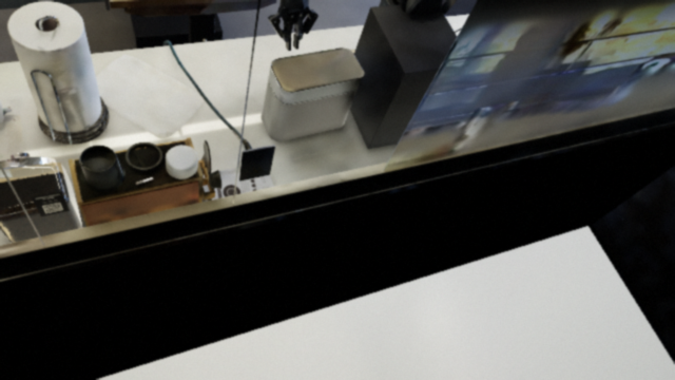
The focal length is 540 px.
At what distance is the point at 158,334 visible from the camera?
1708 mm

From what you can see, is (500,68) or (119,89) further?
(119,89)

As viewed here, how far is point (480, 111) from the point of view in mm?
1334

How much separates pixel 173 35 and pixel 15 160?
5.125 feet

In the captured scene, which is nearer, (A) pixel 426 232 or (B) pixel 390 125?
(B) pixel 390 125

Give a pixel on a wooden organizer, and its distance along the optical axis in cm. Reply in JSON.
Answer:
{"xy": [152, 197], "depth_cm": 117.7}

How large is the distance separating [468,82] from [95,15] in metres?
2.23

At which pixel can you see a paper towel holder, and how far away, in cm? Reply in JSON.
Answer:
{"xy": [107, 118], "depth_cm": 141.4}

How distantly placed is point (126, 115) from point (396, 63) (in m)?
0.73

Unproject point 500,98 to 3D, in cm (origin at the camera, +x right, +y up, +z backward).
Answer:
(39.6, 22.1, -131.4)

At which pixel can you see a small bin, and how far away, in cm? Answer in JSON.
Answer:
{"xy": [311, 120], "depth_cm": 149.9}

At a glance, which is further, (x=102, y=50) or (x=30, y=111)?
(x=102, y=50)

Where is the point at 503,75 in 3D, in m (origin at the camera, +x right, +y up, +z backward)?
(0.374, 0.258, -1.220)

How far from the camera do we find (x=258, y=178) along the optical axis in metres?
1.44

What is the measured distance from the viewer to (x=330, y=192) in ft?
4.62

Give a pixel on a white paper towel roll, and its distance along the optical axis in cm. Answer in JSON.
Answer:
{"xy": [66, 41], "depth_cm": 113.3}

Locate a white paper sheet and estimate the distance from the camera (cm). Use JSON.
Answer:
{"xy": [131, 82], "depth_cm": 150.7}

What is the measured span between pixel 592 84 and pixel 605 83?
57 mm

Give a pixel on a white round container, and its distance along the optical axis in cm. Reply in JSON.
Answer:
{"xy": [180, 157], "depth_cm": 115.6}

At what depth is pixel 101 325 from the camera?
146.2 cm

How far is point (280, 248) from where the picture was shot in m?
1.45

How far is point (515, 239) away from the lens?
2405 millimetres

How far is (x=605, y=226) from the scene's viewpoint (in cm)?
270.1
